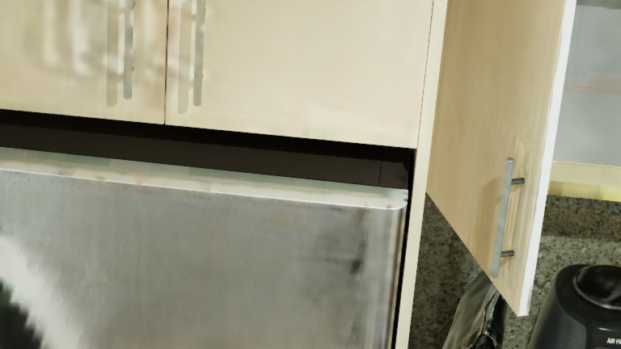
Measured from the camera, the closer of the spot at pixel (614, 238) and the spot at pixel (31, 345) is the spot at pixel (31, 345).
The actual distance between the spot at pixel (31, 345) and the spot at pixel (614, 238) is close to 1.2 m.
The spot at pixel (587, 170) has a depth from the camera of 3.1 m.
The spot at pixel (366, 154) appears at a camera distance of 2.7 m.
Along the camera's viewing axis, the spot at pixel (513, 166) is 2.7 m out.
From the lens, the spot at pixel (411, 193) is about 2.8 m away.
